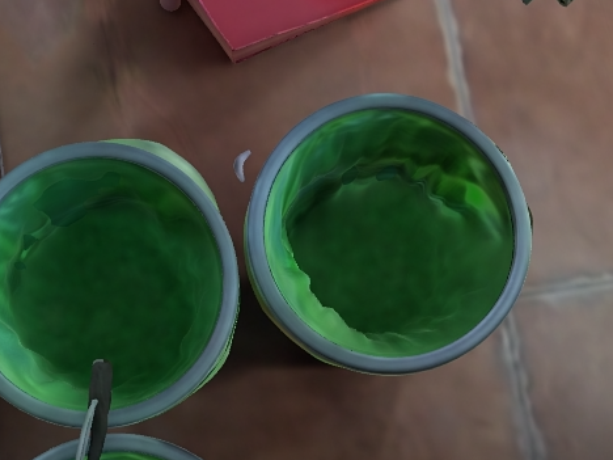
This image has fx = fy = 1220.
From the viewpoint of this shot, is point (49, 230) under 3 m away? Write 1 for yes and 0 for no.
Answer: 1
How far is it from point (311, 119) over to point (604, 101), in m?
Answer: 0.49 m
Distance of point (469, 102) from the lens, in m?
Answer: 1.47 m
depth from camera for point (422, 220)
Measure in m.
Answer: 1.35 m
